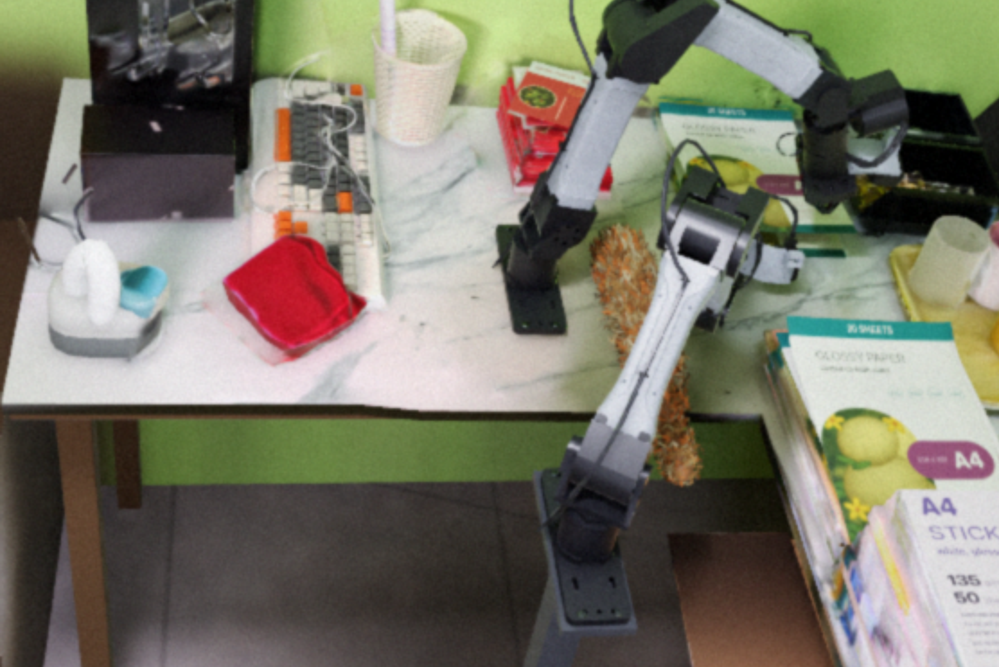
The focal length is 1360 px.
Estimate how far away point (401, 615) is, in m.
2.398
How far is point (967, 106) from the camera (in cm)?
219.6
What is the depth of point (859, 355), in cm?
167.7
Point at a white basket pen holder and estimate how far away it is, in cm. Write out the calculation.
Location: (419, 74)
Edge pixels: (419, 13), (419, 146)
Span in the image = 146 - 13 = 133 px
Actual span: about 18.8 cm
Distance from the camera = focal length * actual span / span in the image = 1360 * 18.8 / 133 = 192.2 cm
